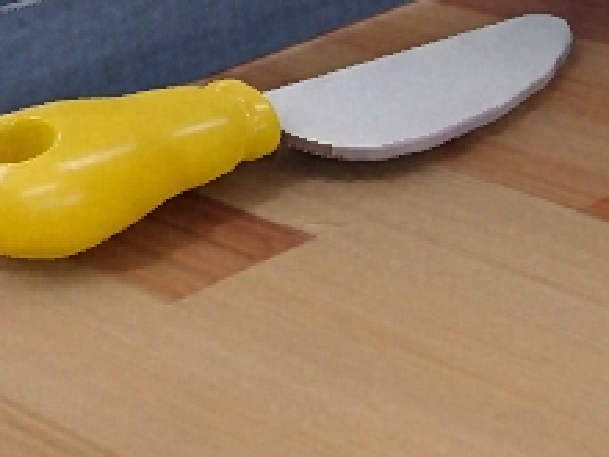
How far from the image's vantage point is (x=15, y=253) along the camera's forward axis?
30.3cm

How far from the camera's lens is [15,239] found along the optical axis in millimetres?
300

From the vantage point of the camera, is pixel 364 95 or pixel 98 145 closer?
pixel 98 145

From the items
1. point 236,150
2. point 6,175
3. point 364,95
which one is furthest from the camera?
point 364,95

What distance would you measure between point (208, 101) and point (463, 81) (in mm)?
51

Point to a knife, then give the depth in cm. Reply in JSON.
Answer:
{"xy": [156, 137], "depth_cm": 31.3}

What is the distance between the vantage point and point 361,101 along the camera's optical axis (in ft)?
1.124

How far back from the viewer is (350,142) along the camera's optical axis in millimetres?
328

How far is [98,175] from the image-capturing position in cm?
30.2

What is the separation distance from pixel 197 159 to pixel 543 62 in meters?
0.076

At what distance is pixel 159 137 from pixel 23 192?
0.025m

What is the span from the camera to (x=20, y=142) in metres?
0.311

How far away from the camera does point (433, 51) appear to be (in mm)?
364

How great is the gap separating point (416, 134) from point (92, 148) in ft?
0.184

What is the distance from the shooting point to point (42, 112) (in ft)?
1.021

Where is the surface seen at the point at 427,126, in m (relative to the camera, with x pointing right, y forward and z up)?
(0.020, 0.337, 0.016)

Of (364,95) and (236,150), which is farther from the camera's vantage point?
(364,95)

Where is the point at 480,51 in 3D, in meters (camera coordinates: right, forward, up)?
(0.030, 0.366, 0.030)
